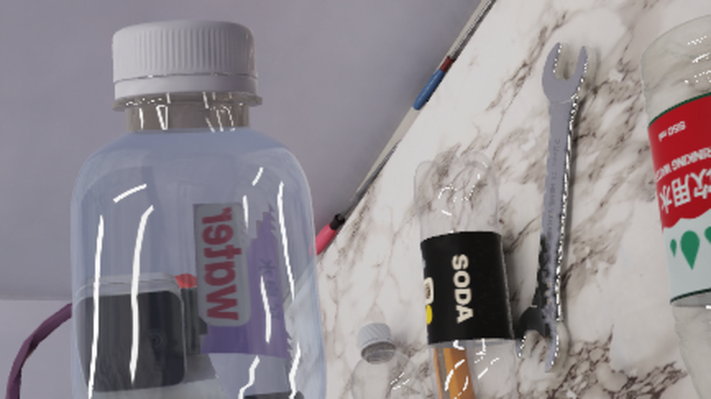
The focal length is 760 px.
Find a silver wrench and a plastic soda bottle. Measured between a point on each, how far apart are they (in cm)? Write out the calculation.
Silver wrench: at (552, 238), depth ≈ 51.3 cm
Plastic soda bottle: at (454, 263), depth ≈ 54.7 cm
Offset across the image ≈ 6.0 cm
Depth offset = 54.7 - 51.3 = 3.4 cm
Total distance = √(offset across the image² + depth offset²) = √(6.0² + 3.4²) = 6.9 cm
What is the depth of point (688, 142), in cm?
34.9
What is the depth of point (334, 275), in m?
0.871
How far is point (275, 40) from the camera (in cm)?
65.5
